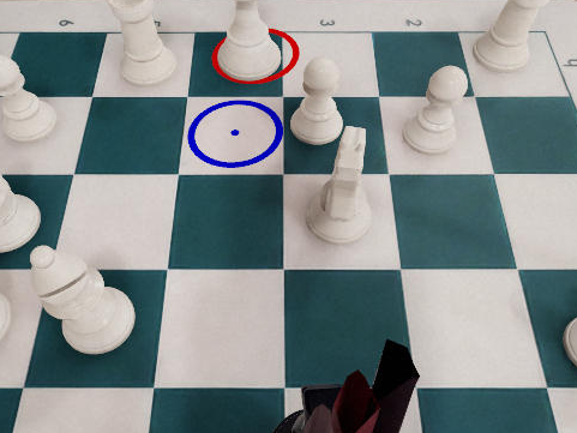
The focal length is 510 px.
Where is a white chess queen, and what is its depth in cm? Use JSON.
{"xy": [244, 52], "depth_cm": 20.1}
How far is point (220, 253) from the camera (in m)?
0.17
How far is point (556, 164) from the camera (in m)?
0.19
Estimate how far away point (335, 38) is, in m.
0.22
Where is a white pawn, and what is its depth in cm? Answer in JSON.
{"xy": [325, 124], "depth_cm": 18.7}
